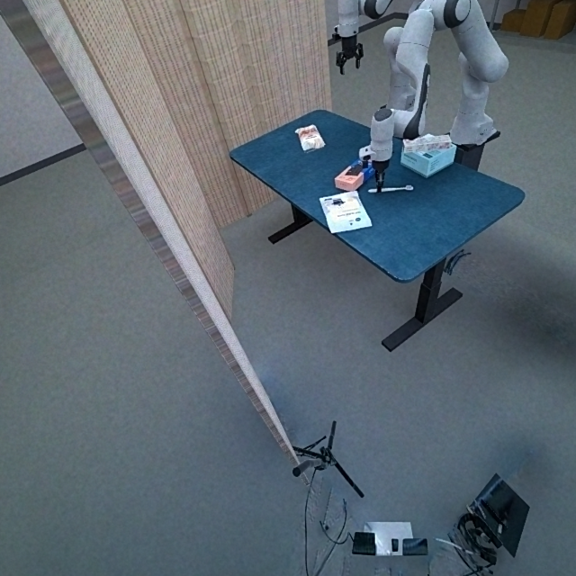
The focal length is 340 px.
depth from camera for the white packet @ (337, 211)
4.9 feet

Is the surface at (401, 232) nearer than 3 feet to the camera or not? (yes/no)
no

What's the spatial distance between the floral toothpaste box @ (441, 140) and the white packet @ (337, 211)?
1.9 feet

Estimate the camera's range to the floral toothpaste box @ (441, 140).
5.0 feet

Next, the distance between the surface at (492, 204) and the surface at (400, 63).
2.2 feet

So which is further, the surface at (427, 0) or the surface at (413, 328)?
the surface at (413, 328)

